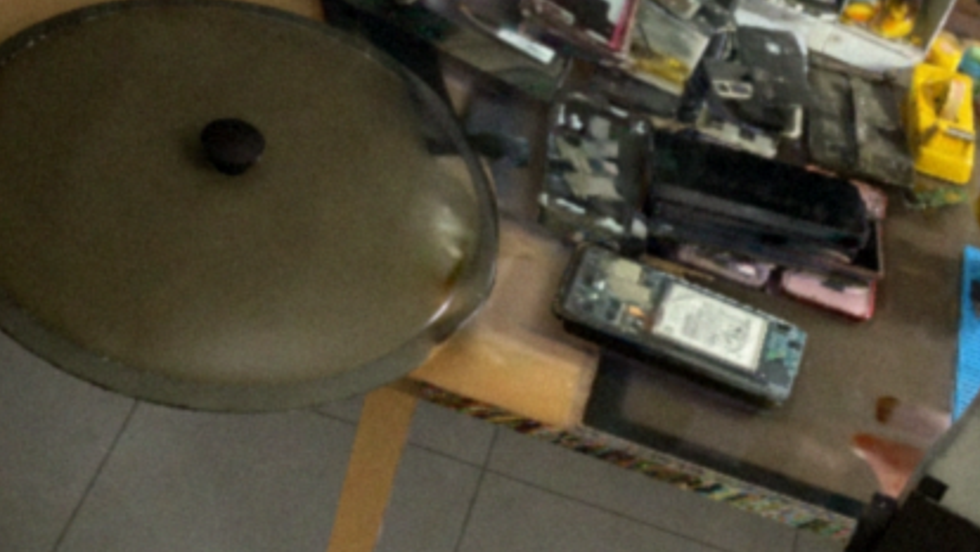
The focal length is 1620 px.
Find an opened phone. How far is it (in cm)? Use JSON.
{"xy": [746, 361], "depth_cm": 110.7}
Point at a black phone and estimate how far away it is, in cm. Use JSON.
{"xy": [732, 185], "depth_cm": 118.2}
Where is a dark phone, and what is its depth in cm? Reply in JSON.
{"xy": [810, 247], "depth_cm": 119.3}
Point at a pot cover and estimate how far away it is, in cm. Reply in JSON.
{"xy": [249, 212], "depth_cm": 103.9}
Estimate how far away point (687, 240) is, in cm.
118.1
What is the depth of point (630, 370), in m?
1.10
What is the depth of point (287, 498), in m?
1.85
